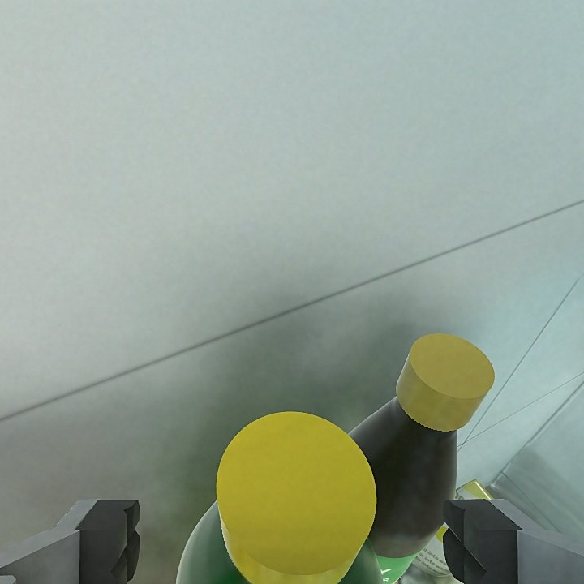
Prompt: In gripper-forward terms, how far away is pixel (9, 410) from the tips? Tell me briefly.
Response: Approximately 0.010 meters.

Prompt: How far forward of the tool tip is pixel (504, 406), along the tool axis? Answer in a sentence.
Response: It's 0.305 meters.

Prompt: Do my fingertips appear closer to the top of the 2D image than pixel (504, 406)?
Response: Nope.

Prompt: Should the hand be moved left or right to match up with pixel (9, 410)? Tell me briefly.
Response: From what I can see, left.

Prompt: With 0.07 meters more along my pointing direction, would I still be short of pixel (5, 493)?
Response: nope

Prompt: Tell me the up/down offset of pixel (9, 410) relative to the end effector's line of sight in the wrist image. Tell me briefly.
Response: Roughly 0.027 meters up.

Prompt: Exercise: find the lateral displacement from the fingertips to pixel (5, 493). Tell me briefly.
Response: Estimate: 0.094 meters left.

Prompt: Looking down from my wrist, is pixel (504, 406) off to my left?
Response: nope

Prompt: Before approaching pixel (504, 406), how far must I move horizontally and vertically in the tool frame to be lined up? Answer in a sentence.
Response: Move the gripper 0.238 meters right and 0.046 meters down.

